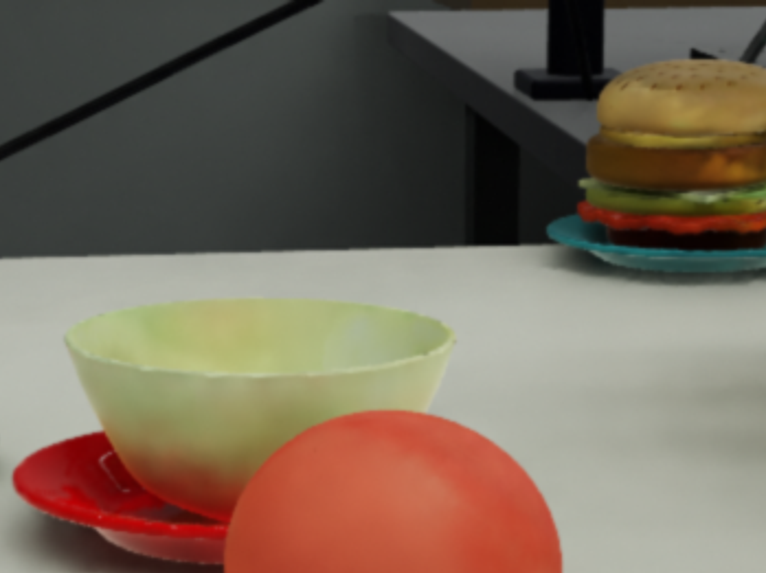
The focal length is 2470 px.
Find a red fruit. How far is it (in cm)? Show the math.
Pixel: (409, 547)
Opposite edges: (224, 570), (561, 570)
Span in the image = 561 - 224 = 337 px
Actual span ~ 5.4 cm
Distance = focal length * actual span / span in the image = 2470 * 5.4 / 337 = 39.6 cm
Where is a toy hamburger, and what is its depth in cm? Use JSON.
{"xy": [648, 110], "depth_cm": 81.9}
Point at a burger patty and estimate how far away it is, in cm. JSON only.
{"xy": [742, 159], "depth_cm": 81.7}
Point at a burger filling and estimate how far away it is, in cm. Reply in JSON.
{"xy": [725, 194], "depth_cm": 81.9}
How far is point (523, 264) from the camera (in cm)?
84.7
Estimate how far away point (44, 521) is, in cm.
53.4
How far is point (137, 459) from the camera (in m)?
0.508
